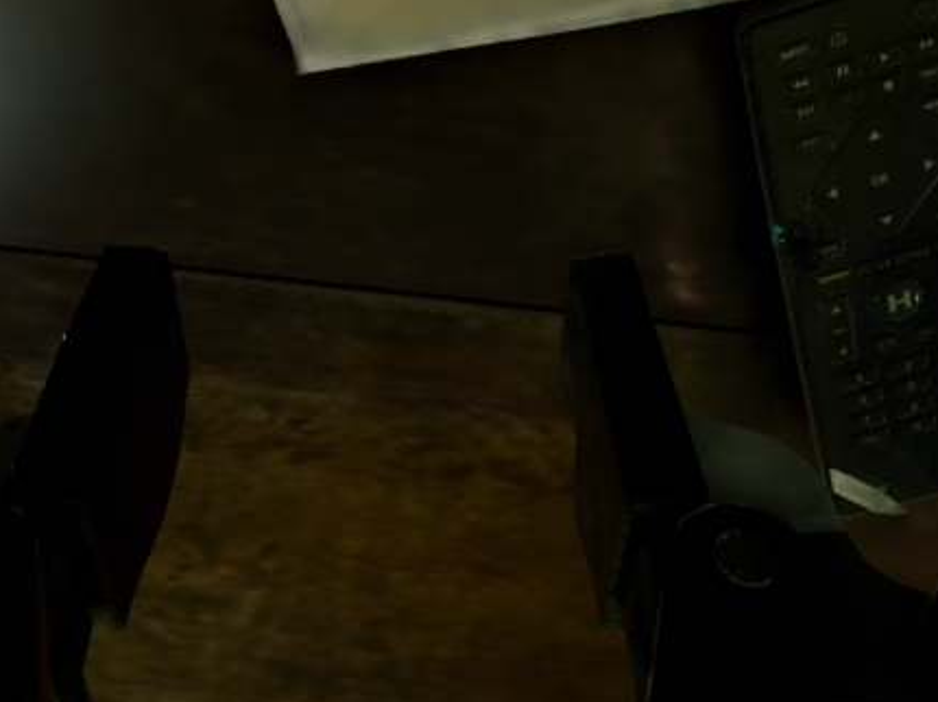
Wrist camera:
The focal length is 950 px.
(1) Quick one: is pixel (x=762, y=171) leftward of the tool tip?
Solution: No.
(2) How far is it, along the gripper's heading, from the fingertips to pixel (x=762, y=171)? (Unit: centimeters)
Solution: Roughly 12.0 cm.
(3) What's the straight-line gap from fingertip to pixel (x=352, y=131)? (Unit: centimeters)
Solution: Roughly 14.7 cm.
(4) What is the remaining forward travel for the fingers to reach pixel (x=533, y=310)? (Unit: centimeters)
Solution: Roughly 12.7 cm.
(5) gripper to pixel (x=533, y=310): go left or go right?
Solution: Right.
